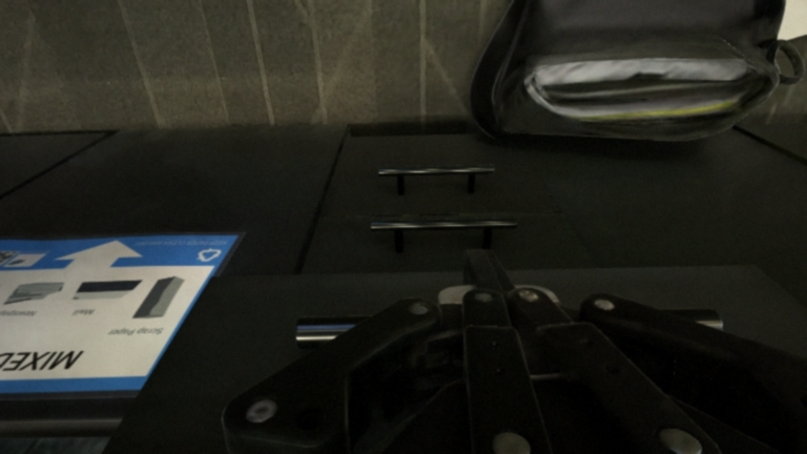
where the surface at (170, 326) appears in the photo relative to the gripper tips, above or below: below
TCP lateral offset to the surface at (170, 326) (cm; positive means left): +22.9
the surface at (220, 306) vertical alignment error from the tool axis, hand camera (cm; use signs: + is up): -3.9
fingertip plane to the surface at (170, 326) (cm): 18.6
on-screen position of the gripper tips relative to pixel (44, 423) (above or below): above
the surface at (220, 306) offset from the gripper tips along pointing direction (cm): 4.9
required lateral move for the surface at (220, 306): left
